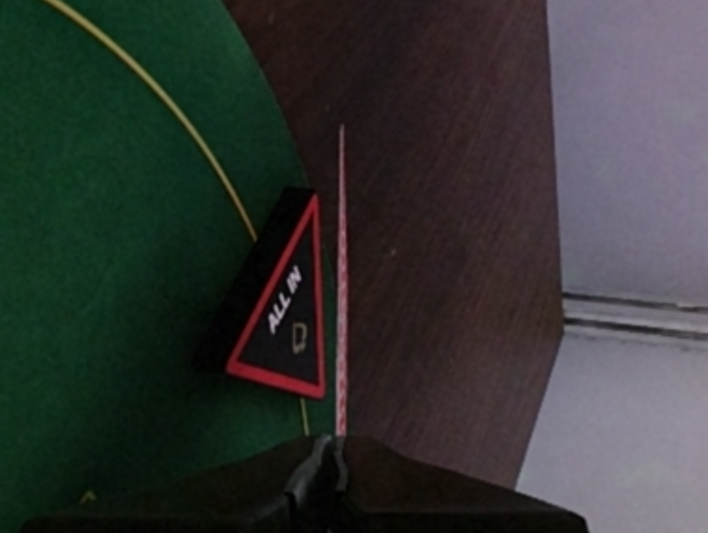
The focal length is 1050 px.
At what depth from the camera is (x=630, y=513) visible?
28.17 inches

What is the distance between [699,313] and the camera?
0.820 meters

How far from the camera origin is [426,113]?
0.451 m

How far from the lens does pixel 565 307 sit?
840 millimetres

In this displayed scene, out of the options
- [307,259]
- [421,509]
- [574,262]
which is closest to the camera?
[421,509]

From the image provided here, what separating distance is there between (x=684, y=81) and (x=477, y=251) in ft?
0.876

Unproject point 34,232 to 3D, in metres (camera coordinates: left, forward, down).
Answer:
(0.067, 0.223, -0.007)

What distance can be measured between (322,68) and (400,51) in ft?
0.242

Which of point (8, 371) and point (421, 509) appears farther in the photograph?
point (8, 371)

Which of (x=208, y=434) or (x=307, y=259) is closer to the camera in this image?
(x=208, y=434)

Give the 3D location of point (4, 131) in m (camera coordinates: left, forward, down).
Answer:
(0.070, 0.211, -0.027)

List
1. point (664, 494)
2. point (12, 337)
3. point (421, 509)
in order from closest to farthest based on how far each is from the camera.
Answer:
point (421, 509) → point (12, 337) → point (664, 494)

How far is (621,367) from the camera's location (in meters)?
0.823

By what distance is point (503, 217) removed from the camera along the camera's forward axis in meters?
0.588

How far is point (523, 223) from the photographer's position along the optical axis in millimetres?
636

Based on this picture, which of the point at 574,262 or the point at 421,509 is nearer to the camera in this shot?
the point at 421,509

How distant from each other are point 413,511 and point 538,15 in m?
0.561

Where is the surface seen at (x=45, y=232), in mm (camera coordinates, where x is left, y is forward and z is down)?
(66, 226, -7)

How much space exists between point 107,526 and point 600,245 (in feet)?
2.541

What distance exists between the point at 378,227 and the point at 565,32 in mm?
376

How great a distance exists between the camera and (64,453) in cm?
24.0

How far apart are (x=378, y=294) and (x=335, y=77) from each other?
3.83 inches

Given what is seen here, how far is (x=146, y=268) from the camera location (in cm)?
26.2
